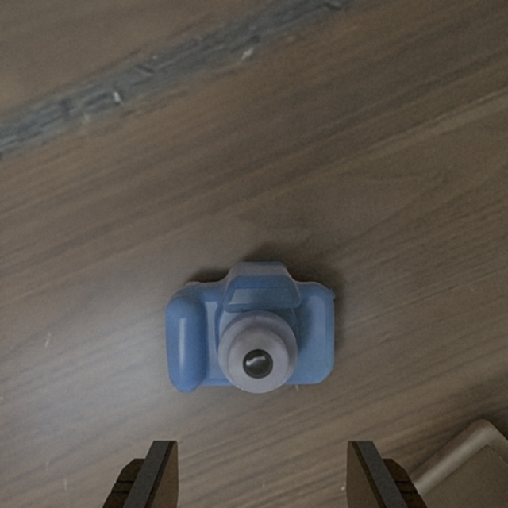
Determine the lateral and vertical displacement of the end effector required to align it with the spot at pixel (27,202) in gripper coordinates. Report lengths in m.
You'd move 0.119 m to the left and 0.084 m up.
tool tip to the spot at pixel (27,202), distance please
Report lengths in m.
About 0.176 m from the spot at pixel (27,202).
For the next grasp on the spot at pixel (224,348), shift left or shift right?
Going by the photo, left.
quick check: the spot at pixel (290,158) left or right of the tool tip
Right, I think.
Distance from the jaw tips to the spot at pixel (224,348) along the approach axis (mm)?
That'd be 63 mm.
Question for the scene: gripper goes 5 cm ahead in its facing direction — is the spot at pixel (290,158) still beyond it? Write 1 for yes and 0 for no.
1
